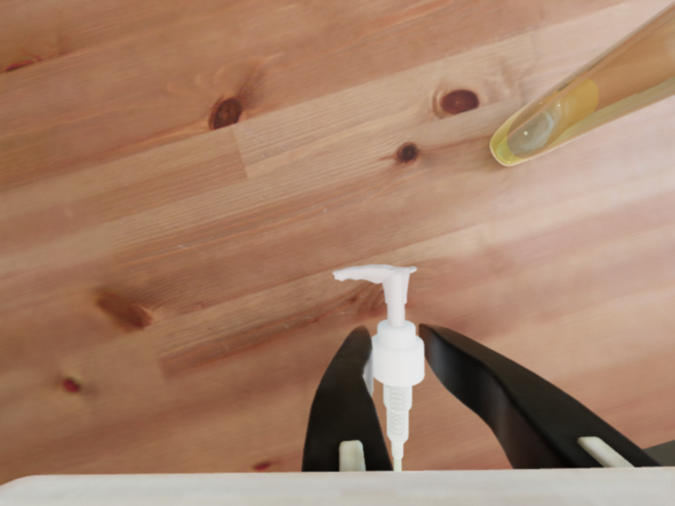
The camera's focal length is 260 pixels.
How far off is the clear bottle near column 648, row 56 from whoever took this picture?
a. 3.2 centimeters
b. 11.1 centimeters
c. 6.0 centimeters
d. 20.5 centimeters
b
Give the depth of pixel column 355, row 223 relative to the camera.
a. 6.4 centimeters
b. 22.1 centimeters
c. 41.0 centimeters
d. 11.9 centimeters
b
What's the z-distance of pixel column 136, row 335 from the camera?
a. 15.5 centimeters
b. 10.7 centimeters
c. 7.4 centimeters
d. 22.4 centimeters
d
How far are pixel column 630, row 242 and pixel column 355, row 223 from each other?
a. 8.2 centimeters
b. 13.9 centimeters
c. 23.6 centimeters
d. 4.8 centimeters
c
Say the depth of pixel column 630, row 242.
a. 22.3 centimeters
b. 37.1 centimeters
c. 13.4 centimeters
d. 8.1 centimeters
a
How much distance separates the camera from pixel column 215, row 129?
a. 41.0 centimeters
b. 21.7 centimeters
b
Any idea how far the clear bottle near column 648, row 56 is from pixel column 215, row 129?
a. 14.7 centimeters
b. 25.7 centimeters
b
